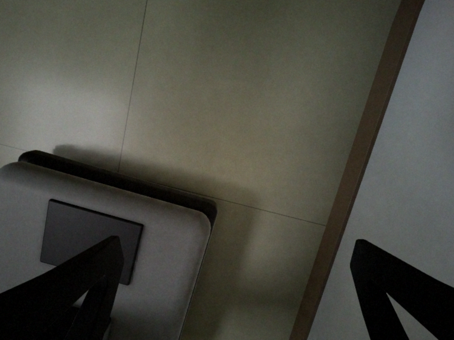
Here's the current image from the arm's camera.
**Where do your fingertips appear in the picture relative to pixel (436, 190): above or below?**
Below

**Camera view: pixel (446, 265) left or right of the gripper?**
Right

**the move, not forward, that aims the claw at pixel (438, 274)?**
279 millimetres right; 230 millimetres down

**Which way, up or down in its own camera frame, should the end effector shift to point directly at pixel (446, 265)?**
Down

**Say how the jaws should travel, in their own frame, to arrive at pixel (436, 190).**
302 millimetres right; 148 millimetres down; 294 millimetres forward

